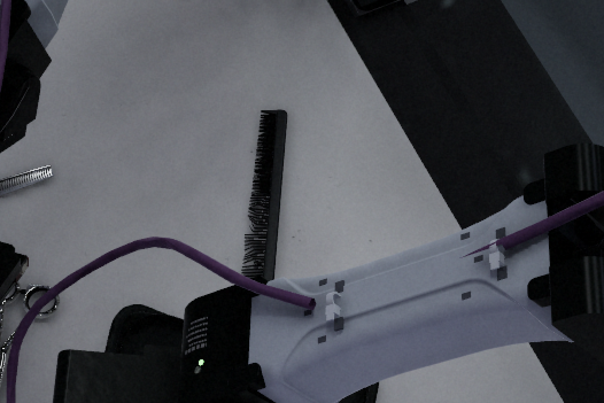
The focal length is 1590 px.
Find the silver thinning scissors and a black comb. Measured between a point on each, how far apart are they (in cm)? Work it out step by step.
Silver thinning scissors: at (16, 184), depth ≈ 124.3 cm
Black comb: at (266, 147), depth ≈ 125.6 cm
Difference across the image ≈ 19.8 cm
Depth difference = 125.6 - 124.3 = 1.3 cm
Straight-line distance = sqrt(difference across the image^2 + depth difference^2) = sqrt(19.8^2 + 1.3^2) = 19.8 cm
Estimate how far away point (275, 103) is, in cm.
127.9
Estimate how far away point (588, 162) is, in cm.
74.2
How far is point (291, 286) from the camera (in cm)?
83.5
